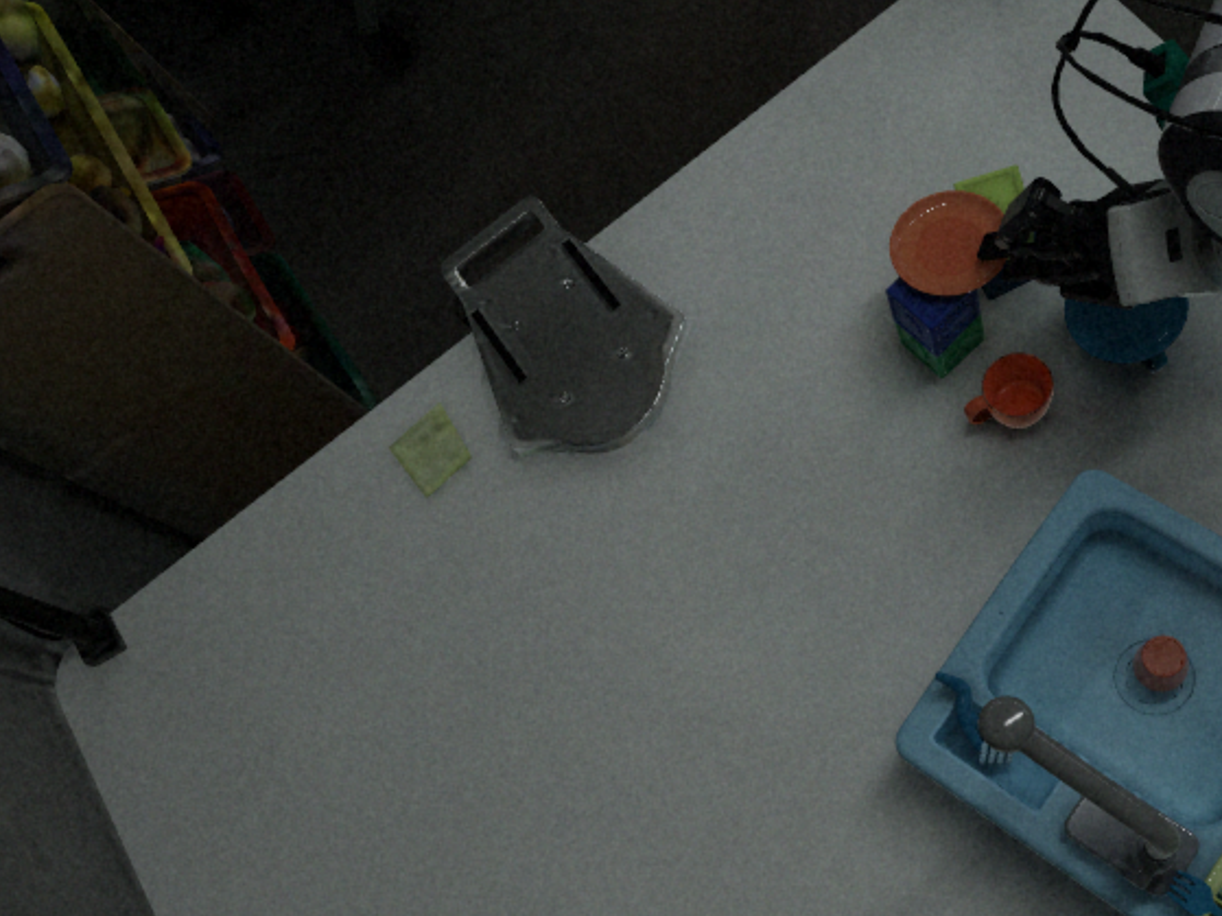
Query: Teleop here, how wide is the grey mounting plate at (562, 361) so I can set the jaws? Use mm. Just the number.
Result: 174
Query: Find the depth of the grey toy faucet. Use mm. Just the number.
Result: 721
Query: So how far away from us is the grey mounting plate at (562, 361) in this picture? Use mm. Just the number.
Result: 1159
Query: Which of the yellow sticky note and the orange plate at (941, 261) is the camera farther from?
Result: yellow sticky note
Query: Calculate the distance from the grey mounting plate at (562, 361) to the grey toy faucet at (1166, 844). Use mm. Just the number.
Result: 711
